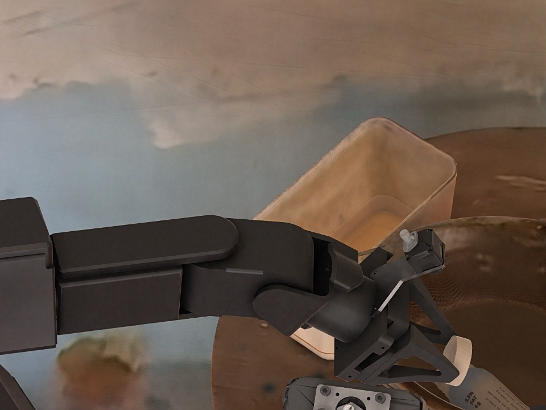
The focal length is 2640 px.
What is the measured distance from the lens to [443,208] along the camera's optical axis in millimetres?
2530

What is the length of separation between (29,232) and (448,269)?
526 mm

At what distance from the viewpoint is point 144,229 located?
2.116 meters

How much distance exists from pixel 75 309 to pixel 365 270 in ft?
0.839

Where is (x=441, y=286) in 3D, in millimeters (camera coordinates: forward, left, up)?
(2462, -157, -76)

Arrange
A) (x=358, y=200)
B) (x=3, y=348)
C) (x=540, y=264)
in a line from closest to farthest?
1. (x=3, y=348)
2. (x=540, y=264)
3. (x=358, y=200)

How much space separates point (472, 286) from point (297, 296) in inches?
15.36

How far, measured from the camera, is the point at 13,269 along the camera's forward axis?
2054 mm

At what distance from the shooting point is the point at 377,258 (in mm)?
2193

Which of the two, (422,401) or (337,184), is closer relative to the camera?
(422,401)

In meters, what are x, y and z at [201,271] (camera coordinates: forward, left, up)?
(2.112, 0.057, -0.053)

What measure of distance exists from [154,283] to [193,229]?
0.055 metres

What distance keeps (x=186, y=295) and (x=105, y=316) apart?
69 millimetres

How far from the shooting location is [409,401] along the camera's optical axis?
1741mm

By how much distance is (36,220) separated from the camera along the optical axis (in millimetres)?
2085

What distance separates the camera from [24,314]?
207.6 centimetres

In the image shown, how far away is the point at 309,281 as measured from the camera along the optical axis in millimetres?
2126

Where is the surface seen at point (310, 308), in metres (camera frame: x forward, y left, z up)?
(2.127, -0.030, -0.084)

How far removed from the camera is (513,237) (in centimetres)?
244.1

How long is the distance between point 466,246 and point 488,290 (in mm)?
54

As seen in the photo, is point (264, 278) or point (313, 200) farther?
point (313, 200)

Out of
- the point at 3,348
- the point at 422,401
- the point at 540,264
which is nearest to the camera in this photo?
the point at 422,401

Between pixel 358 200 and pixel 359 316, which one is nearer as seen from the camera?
pixel 359 316
